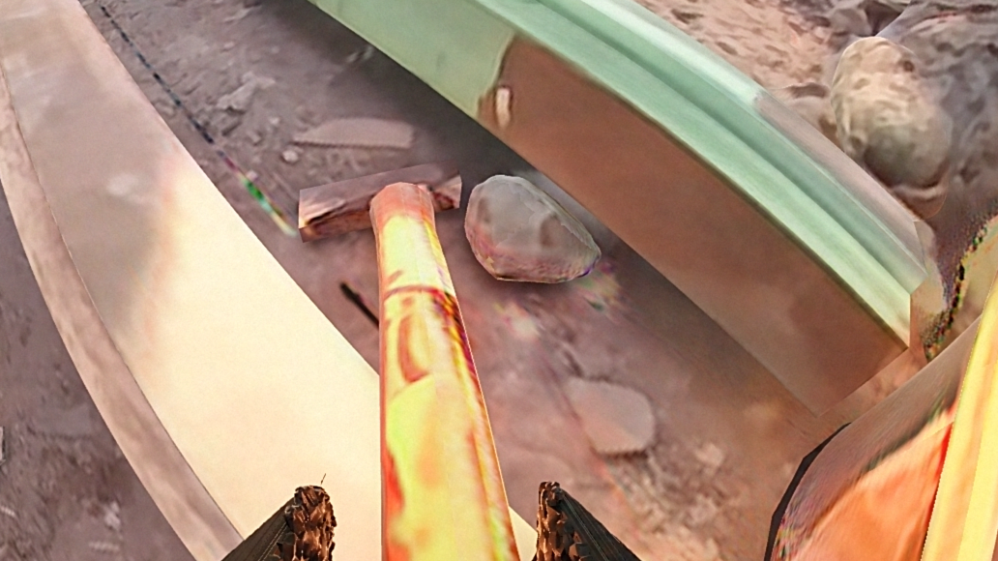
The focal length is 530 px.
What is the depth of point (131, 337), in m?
0.135
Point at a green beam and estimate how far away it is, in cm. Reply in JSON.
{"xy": [757, 258], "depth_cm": 15.8}
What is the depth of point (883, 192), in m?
0.186
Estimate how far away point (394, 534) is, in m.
0.096
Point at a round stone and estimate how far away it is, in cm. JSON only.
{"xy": [515, 250], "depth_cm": 21.7}
